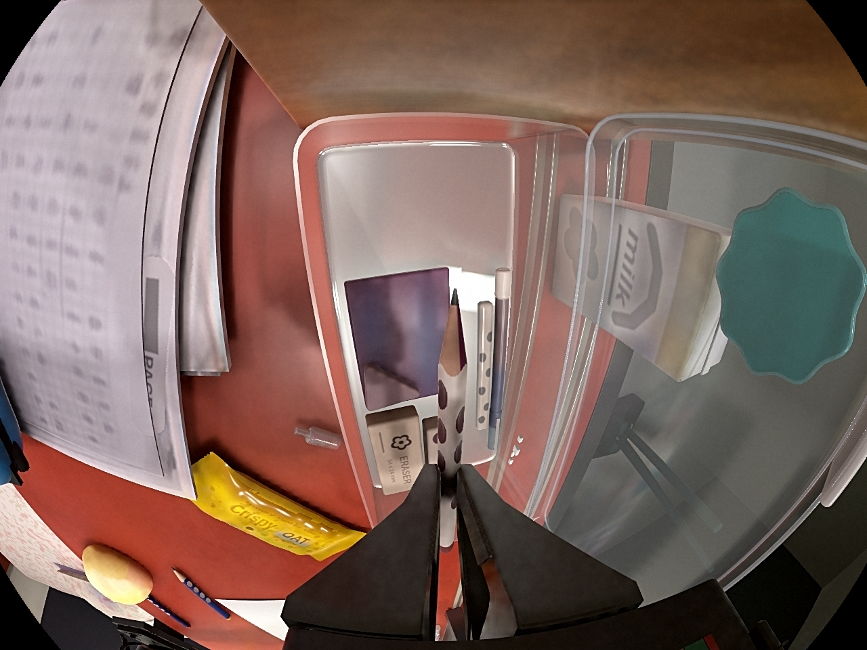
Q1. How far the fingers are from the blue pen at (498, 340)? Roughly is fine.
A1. 7 cm

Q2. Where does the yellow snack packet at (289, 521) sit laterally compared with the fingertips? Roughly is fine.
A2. left 9 cm

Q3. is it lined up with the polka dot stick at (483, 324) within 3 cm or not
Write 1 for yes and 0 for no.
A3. 0

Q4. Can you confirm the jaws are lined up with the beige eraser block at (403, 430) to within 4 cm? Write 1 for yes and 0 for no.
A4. 1

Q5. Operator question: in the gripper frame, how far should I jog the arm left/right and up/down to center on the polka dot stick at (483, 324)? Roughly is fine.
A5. right 2 cm and up 4 cm

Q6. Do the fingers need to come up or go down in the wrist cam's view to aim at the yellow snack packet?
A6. down

